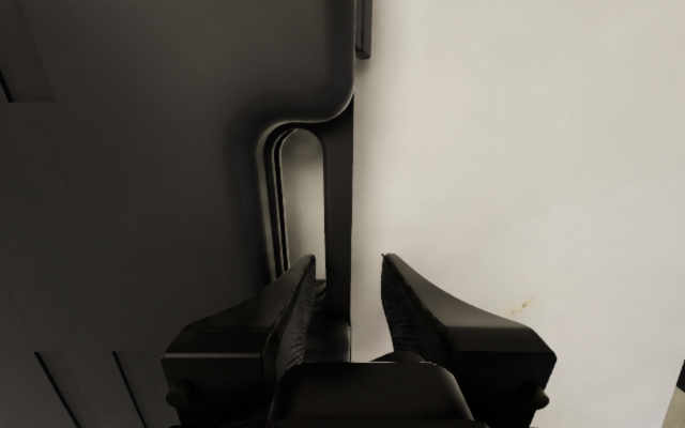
For this image, determine the depth of pixel (336, 186). I need it in centimeters. Number only.
11
What is the true 3D distance from pixel (370, 294) to pixel (428, 122) in centimeters? Number only.
12
Estimate depth: pixel (428, 122). I need it in centimeters. Number only.
14
Which is the closer of the two, pixel (30, 322) or pixel (370, 294)?
pixel (30, 322)
Estimate the distance that separates pixel (421, 208) and pixel (591, 192). I need it in centimeters. Number only.
11
What is the distance between pixel (231, 215) and pixel (30, 322), measured point to point in centimeters? Number only.
11
How far does pixel (231, 215) lie from the point of view of this shot in centimeters? Number only.
10
How far does pixel (591, 192) lie from the point of view of this shot in centimeters? Number only.
16
